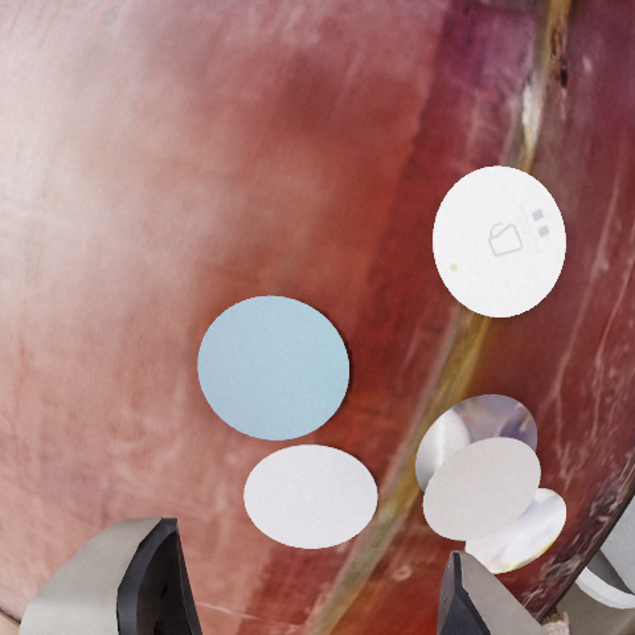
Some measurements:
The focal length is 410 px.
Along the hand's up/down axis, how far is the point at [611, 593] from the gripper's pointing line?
down by 0.216 meters

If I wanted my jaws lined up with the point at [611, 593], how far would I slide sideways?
right by 0.265 meters

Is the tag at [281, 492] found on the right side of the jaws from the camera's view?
no

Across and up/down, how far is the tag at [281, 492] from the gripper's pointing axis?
left by 0.015 meters, down by 0.022 meters

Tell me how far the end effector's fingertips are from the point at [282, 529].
0.073 meters

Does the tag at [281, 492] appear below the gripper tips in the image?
no

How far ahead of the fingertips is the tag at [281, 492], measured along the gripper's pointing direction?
0.058 meters

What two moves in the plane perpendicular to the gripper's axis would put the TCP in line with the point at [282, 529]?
left by 0.015 meters, down by 0.041 meters

